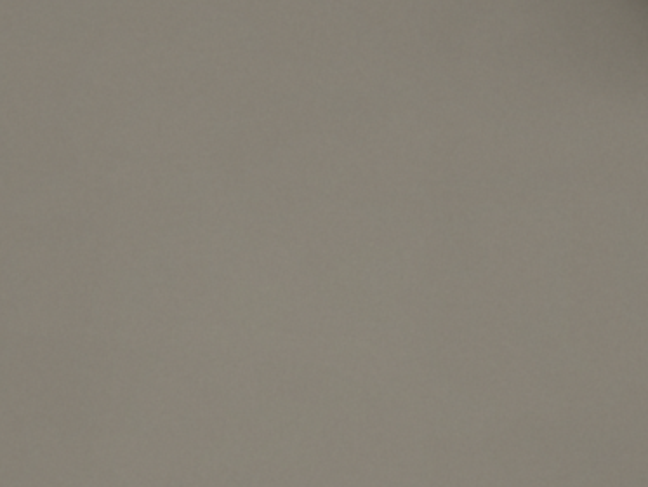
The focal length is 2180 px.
Distance of the spot at pixel column 198, row 430 from the lens in inches? Use a full sentence.
From where the picture was taken, the spot at pixel column 198, row 430 is about 11.8 inches away.

If you measured straight from the spot at pixel column 284, row 105 to the spot at pixel column 198, row 430 with a ruler, what would you get in inches? Use a full sentence.
distance from the spot at pixel column 284, row 105 to the spot at pixel column 198, row 430 is roughly 1.9 inches

For this image, determine the depth of the spot at pixel column 284, row 105. (Unit: inches) Use a full sentence.
The spot at pixel column 284, row 105 sits 12.2 inches from the camera.

In three-dimensional space, how far apart are the spot at pixel column 600, row 25 and the spot at pixel column 51, row 100 in inches? Use a full sentence.
Going straight from the spot at pixel column 600, row 25 to the spot at pixel column 51, row 100 covers 3.1 inches.

For this image, is the spot at pixel column 152, row 253 less than 6 inches away from the camera?
no

